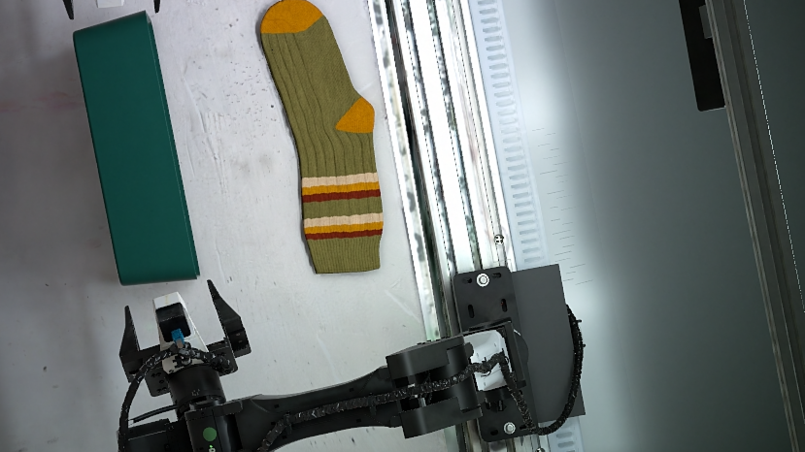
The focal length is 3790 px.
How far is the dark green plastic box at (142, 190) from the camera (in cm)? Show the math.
Real span ≈ 29.7 cm
Edge pixels: (110, 20), (160, 283)
Apparent span = √((160 − 110)² + (283 − 20)²) = 268 px
Distance = focal length × real span ÷ apparent span = 3790 × 29.7 ÷ 268 = 420.0 cm
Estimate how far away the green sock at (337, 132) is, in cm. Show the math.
Real span ≈ 9.3 cm
Edge pixels: (296, 142), (373, 124)
Apparent span = √((373 − 296)² + (142 − 124)²) = 79 px
Distance = focal length × real span ÷ apparent span = 3790 × 9.3 ÷ 79 = 446.2 cm
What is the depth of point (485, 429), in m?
4.417
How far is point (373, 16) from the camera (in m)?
4.472
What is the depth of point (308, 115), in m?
4.431
